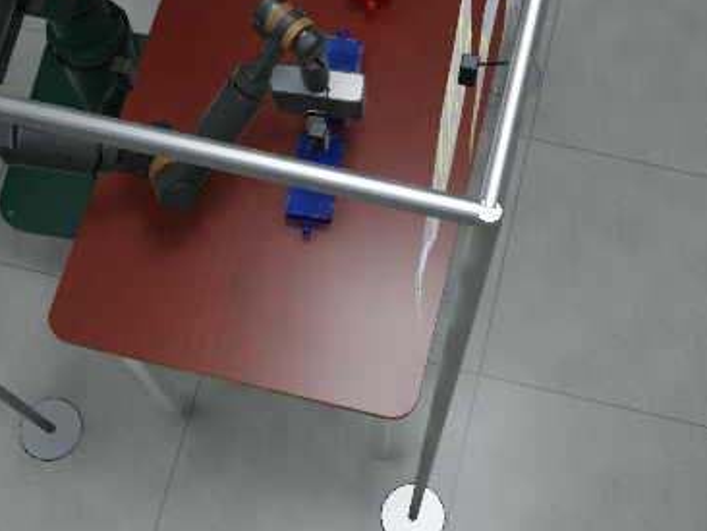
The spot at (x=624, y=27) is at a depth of 280cm.
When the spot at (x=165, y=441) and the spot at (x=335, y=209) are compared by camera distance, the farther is the spot at (x=165, y=441).
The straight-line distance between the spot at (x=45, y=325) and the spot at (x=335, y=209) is 100cm.
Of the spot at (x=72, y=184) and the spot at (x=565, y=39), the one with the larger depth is the spot at (x=565, y=39).
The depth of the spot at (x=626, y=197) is 265cm.
